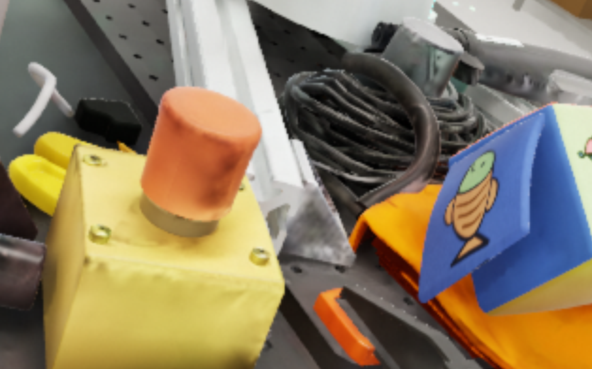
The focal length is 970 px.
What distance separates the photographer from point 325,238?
45.1 centimetres

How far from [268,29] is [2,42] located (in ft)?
0.702

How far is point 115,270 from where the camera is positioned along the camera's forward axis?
0.328 metres

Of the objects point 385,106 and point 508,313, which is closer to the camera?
point 508,313

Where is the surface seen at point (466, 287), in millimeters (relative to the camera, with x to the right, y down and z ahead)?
(82, 49, 461)

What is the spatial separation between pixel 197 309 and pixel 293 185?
9.8 cm

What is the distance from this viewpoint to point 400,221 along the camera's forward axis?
470 mm

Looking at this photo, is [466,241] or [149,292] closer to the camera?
[149,292]

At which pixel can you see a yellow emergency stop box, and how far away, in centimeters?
[172, 230], 34.9 centimeters

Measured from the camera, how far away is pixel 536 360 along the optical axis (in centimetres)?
44.1

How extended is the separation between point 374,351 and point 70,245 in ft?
0.427

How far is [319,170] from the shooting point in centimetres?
51.7

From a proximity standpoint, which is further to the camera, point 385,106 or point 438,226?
point 385,106

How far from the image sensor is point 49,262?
383 mm

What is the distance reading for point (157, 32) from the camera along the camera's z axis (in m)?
0.624

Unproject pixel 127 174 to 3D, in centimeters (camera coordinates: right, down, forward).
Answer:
(-6.4, -0.4, 37.3)

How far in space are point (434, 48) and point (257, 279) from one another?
24.4cm

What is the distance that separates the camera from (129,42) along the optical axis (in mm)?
594
